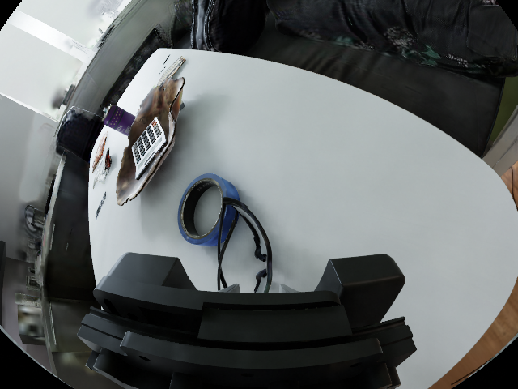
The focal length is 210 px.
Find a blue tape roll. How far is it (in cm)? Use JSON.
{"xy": [189, 192], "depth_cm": 28.6}
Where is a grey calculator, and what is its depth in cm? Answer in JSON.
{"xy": [145, 145], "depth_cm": 40.5}
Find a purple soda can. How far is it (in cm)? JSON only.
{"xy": [122, 123], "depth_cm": 49.1}
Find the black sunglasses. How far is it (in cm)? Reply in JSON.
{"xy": [264, 275], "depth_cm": 20.3}
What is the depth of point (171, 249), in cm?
31.2
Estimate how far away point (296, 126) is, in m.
0.250
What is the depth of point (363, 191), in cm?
18.7
